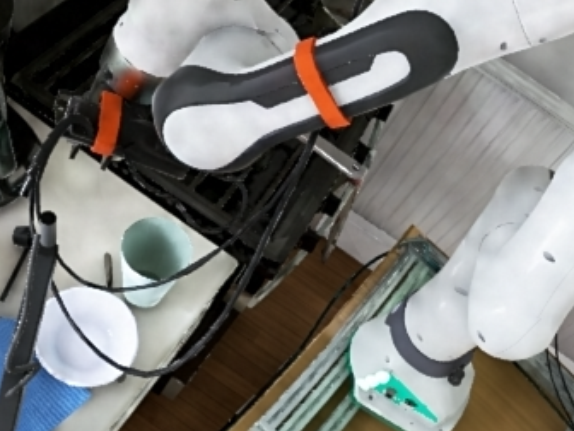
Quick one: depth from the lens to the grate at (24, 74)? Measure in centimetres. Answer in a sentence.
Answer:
Its depth is about 90 centimetres.
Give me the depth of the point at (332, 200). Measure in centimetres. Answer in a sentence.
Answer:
The point at (332, 200) sits about 108 centimetres away.
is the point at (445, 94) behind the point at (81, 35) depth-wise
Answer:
yes
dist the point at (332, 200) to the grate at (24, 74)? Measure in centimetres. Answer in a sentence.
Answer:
It's about 59 centimetres.
